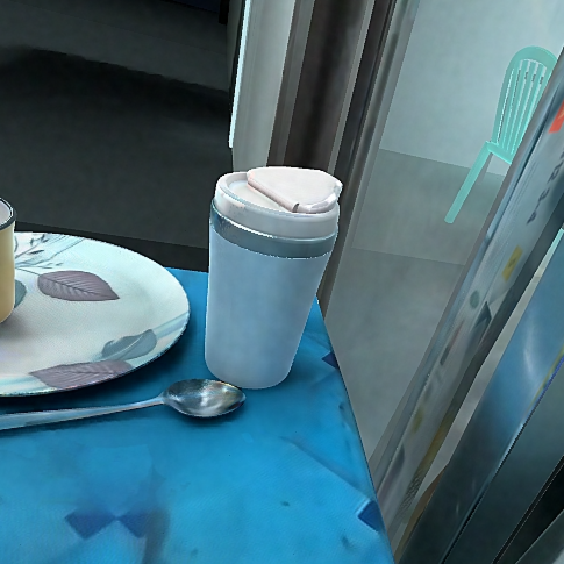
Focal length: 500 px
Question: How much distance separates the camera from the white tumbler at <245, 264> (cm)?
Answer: 33.2

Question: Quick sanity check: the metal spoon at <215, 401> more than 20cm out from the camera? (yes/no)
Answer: Yes

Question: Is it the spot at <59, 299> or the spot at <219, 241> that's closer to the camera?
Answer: spot at <219, 241>

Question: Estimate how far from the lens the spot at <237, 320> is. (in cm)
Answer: 35.5

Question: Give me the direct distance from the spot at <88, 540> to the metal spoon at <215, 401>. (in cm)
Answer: 12.8

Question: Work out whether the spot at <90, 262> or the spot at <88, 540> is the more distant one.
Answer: spot at <90, 262>

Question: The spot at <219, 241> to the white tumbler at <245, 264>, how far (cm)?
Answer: 2.4

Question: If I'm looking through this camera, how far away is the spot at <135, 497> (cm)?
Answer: 28.6

